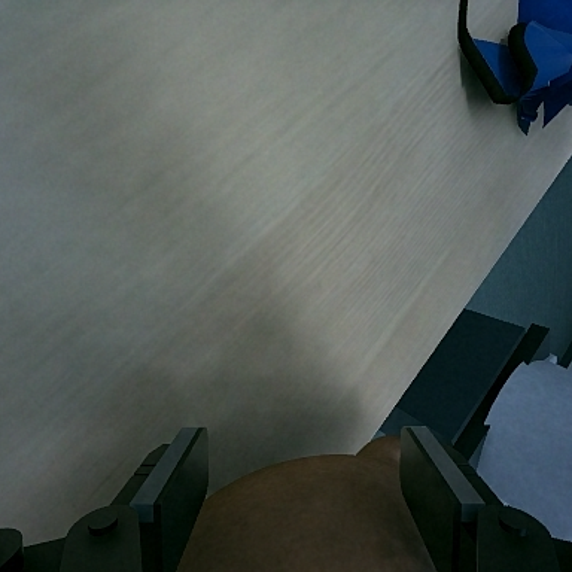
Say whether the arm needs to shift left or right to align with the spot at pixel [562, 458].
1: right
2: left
1
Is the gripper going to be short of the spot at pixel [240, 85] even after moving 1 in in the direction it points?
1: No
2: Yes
1
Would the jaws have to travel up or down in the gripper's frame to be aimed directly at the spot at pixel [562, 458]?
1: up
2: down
2
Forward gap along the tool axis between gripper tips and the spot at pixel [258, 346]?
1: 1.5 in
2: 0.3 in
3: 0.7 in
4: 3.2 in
1
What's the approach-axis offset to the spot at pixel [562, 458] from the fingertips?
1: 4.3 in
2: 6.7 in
2
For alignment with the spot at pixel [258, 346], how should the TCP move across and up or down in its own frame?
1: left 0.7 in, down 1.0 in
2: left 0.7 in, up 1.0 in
2
